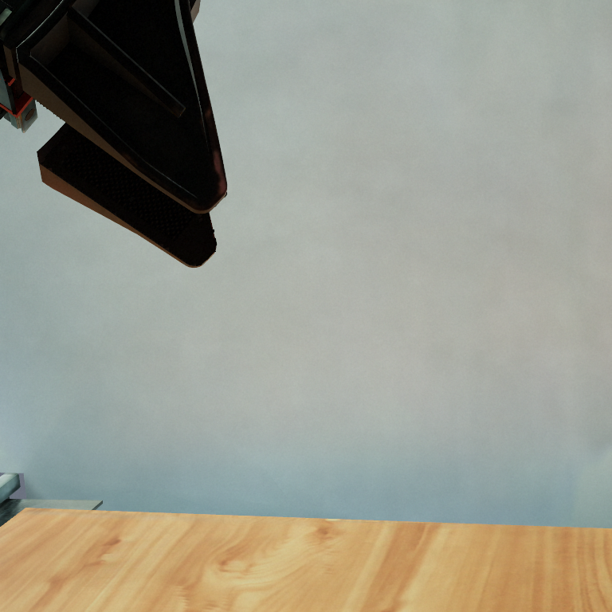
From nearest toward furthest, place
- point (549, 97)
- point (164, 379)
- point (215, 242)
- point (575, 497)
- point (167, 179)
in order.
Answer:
point (167, 179) → point (215, 242) → point (549, 97) → point (575, 497) → point (164, 379)

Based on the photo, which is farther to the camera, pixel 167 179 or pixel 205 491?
pixel 205 491

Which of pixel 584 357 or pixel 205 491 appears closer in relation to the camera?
pixel 584 357

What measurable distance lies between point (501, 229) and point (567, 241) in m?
0.04

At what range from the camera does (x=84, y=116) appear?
1.269 ft

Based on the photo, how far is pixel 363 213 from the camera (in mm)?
713

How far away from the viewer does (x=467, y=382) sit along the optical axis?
2.363 ft

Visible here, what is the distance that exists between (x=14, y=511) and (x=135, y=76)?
450 mm

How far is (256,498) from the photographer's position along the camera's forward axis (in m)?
0.77

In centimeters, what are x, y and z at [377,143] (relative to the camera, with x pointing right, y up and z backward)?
(4.2, 9.5, -70.3)

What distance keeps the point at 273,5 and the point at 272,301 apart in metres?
0.18

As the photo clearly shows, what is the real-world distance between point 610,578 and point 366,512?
19.5 centimetres

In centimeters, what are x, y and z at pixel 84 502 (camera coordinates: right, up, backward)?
(-14.4, -12.8, -78.2)

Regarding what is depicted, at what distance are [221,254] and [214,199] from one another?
342 millimetres

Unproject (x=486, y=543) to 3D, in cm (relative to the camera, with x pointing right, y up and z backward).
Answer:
(9.7, -12.7, -64.6)

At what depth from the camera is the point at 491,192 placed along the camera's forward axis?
693 mm

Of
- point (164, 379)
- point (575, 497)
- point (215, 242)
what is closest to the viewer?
point (215, 242)

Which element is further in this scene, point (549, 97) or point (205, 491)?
point (205, 491)

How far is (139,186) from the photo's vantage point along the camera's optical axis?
1.540ft

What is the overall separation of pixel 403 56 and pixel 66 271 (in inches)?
9.96

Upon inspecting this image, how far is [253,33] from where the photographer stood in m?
0.71

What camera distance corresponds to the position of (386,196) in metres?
0.71

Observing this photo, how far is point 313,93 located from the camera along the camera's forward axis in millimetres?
705
